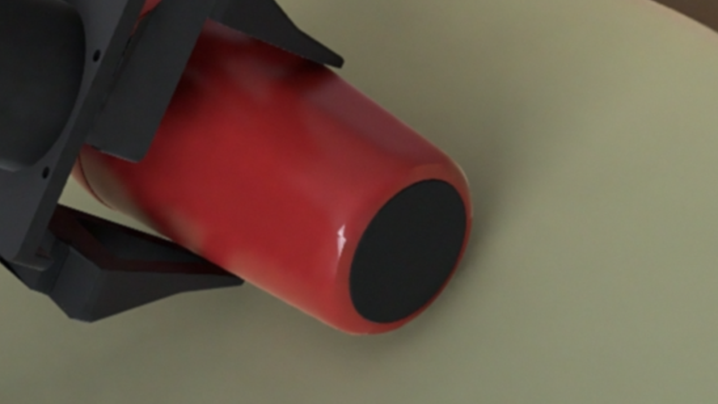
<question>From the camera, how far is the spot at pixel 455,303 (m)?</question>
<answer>0.733 meters.</answer>
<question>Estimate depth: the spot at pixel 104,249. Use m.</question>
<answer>0.723 meters.</answer>
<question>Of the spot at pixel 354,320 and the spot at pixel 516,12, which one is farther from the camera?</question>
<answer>The spot at pixel 516,12.</answer>
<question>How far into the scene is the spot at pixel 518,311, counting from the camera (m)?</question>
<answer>0.720 meters.</answer>
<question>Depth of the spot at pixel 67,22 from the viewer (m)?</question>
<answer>0.685 meters.</answer>
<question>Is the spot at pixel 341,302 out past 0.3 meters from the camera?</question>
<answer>Yes.</answer>
